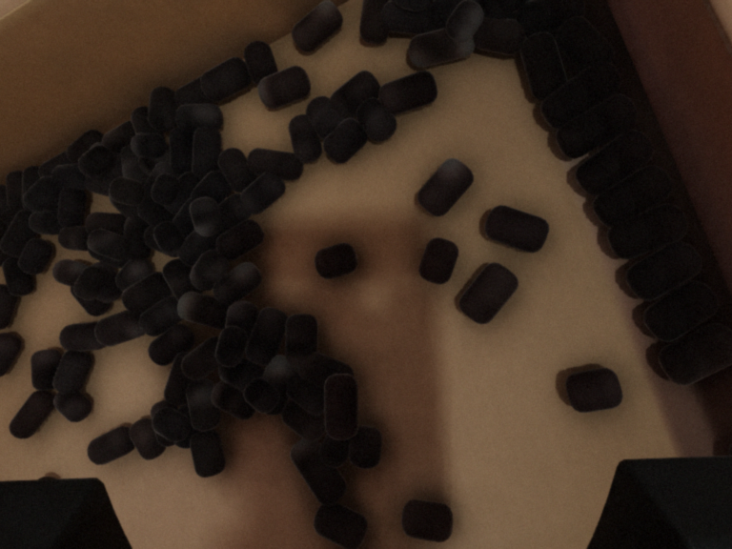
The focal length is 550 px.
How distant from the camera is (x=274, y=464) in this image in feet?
0.904

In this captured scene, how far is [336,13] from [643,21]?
0.457 ft

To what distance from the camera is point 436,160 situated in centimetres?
26.3

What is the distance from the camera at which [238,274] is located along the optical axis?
27.4cm

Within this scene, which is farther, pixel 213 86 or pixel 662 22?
pixel 213 86

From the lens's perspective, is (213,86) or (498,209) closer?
(498,209)

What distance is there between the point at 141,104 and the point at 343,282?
0.523 feet

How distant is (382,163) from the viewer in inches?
10.67

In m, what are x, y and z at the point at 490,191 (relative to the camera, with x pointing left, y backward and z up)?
(-0.057, -0.253, 0.038)

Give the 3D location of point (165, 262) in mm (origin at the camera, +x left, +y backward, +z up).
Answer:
(112, -307, 7)

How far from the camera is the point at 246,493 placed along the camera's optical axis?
27.9 centimetres

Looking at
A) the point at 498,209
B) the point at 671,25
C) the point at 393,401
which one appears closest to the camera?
the point at 671,25

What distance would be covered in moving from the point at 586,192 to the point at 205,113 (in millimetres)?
191

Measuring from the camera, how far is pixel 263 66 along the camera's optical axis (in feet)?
0.920

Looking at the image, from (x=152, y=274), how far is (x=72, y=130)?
103mm

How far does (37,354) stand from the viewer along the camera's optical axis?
311mm

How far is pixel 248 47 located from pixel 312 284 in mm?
127

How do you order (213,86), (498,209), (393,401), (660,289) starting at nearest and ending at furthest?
(660,289) → (498,209) → (393,401) → (213,86)

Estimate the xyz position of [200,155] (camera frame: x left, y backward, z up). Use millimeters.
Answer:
(87, -287, 62)

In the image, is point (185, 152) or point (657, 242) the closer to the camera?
point (657, 242)

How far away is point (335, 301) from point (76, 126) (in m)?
0.183

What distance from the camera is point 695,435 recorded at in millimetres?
220

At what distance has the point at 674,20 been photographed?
0.177 metres
